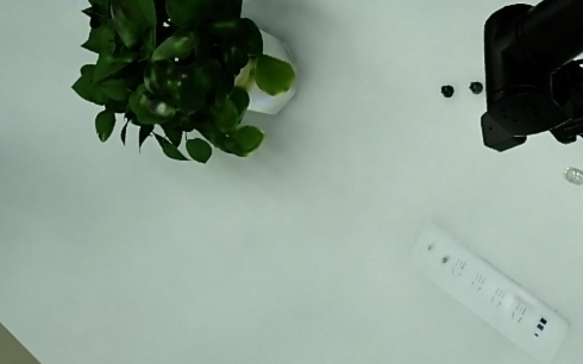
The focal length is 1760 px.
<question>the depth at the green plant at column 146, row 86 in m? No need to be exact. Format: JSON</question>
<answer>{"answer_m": 2.6}</answer>
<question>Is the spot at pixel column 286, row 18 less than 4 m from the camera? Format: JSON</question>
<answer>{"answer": true}</answer>
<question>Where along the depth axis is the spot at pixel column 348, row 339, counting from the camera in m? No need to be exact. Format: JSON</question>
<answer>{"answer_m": 2.6}</answer>
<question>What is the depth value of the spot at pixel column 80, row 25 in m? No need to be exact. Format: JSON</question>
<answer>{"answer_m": 3.2}</answer>
